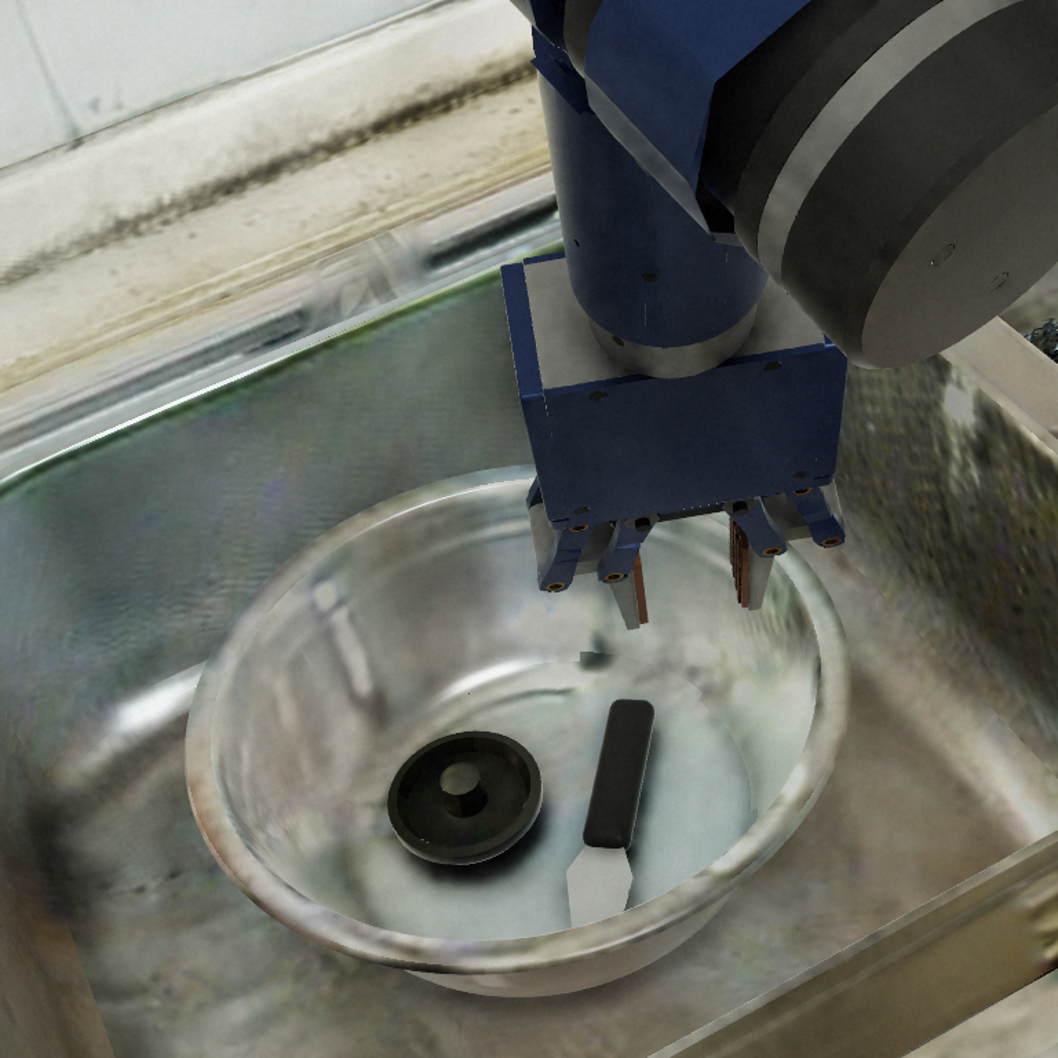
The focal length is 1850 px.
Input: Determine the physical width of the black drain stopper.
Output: About 2.4 inches
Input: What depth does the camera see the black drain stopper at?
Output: About 29.0 inches
